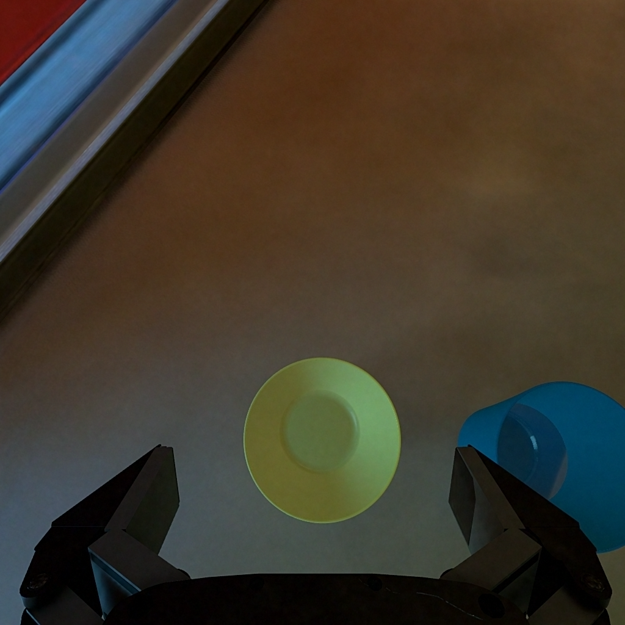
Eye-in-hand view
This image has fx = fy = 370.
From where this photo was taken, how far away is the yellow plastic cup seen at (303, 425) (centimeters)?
approx. 26.9 cm
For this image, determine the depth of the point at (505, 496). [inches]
approx. 4.6 in
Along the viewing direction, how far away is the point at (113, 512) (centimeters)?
approx. 11.1 cm
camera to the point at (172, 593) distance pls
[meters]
approx. 0.075 m
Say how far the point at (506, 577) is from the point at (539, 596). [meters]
approx. 0.027 m
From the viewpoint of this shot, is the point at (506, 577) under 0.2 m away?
yep
